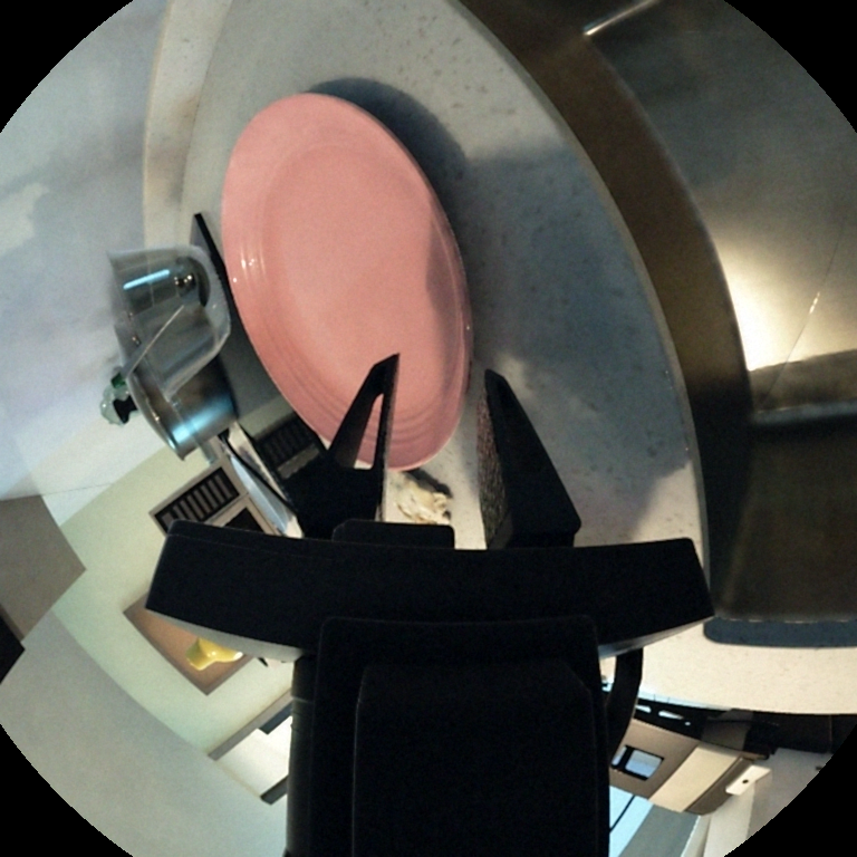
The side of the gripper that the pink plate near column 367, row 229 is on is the left.
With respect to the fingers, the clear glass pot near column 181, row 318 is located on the left.
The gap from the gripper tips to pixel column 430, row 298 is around 1.5 inches.
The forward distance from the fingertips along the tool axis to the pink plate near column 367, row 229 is 2.3 inches.
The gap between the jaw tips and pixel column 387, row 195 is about 3.1 inches.
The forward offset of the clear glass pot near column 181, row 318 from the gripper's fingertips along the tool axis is 5.3 inches.
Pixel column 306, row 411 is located 5.7 inches from the end effector's fingertips.
